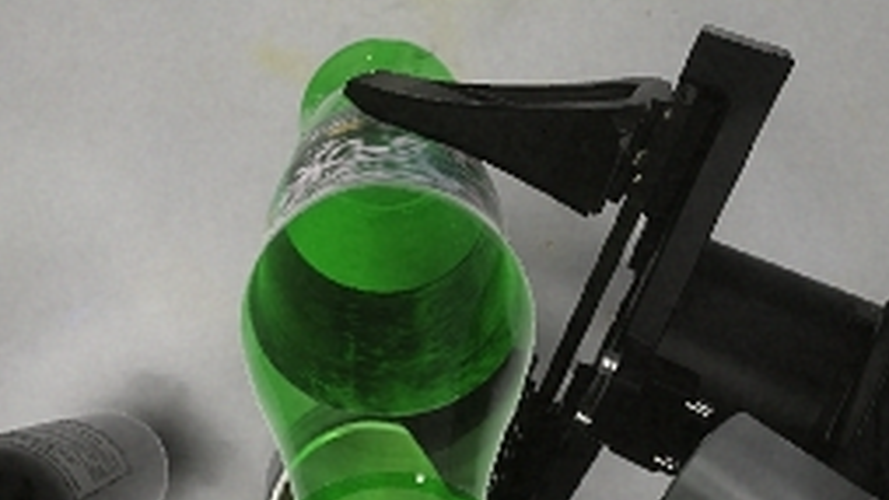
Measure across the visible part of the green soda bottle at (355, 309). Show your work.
Physical size ≈ 5.8 cm
Opposite edges: (241, 313), (534, 304)
Size in pixels = √((534 - 241)² + (313 - 304)²) = 293 px
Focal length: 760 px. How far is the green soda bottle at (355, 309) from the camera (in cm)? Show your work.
Distance = focal length · physical size / size in pixels = 760 · 5.8 / 293 = 15.0 cm
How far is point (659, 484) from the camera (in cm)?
38.6
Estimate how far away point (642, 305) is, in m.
0.162
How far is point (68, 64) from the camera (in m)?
0.393
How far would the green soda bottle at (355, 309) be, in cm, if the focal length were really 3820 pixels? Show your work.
Distance = focal length · physical size / size in pixels = 3820 · 5.8 / 293 = 75.6 cm
